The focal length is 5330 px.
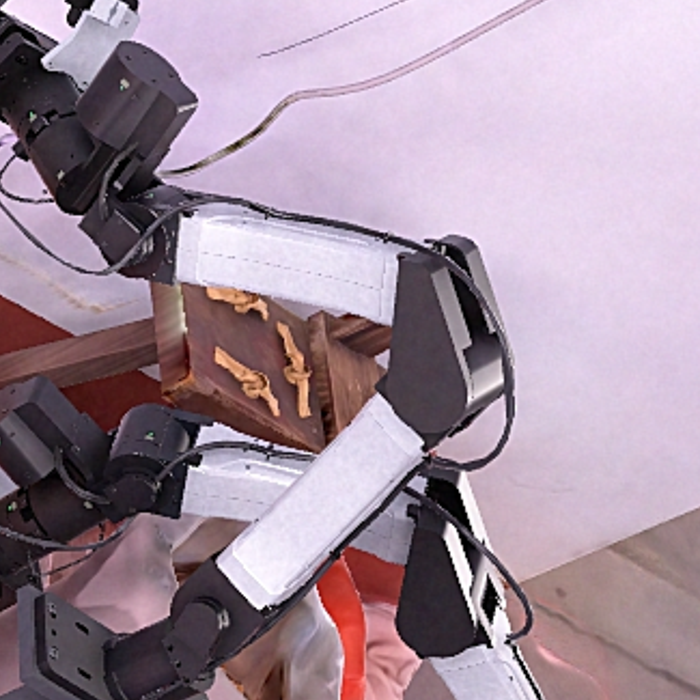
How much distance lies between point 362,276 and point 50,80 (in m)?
0.30

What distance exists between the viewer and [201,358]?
14.102 ft

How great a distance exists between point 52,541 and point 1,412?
116mm

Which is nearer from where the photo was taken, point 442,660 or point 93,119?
point 93,119

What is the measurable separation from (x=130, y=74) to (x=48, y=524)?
1.431ft

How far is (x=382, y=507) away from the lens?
12.706ft

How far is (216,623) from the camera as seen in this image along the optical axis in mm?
3899

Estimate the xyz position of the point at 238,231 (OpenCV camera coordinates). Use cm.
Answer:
(-8.1, -8.6, 384.8)

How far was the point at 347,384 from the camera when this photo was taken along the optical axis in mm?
4451

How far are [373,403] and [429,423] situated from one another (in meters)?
0.05

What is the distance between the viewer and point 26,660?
3915 mm

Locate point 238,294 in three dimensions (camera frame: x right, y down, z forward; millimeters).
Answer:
(-92, -46, 4370)

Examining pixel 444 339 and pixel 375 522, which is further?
pixel 375 522

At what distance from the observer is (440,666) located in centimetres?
412.7

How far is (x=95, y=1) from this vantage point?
3933 millimetres

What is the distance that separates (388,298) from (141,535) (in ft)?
1.82

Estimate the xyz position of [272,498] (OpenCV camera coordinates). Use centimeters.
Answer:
(-5.9, 11.4, 407.3)

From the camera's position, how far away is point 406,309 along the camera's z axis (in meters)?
3.78

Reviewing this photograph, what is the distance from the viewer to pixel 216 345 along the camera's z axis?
14.195 ft

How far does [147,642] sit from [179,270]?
29.1 centimetres
